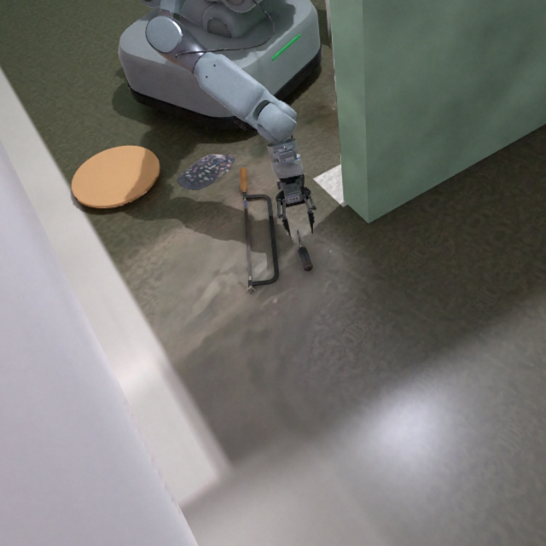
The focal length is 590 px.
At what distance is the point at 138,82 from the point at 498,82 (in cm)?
117.6

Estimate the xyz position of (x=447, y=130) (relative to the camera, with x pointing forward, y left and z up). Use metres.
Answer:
(1.596, -0.471, 0.384)

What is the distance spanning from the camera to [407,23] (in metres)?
1.283

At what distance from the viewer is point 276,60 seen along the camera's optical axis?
6.258 ft

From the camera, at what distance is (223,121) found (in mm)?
1933

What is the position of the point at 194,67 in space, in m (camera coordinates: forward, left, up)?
(1.480, 0.198, 0.514)

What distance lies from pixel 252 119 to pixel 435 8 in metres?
0.484

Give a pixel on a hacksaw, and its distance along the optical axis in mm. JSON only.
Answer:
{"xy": [242, 172], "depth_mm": 1852}

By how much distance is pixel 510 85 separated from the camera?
1.616 meters

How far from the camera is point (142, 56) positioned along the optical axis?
1954mm

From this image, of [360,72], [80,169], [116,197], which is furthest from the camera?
[80,169]

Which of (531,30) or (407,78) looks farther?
(531,30)

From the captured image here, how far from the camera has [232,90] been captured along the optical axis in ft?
4.761

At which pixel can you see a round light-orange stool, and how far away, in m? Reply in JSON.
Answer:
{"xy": [119, 177], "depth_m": 1.909}

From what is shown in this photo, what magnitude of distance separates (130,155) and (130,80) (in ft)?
1.012

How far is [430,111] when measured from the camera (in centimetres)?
150.8

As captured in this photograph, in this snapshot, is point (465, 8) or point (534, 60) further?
point (534, 60)

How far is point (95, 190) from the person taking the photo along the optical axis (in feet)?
6.176

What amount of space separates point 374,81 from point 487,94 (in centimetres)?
42.9
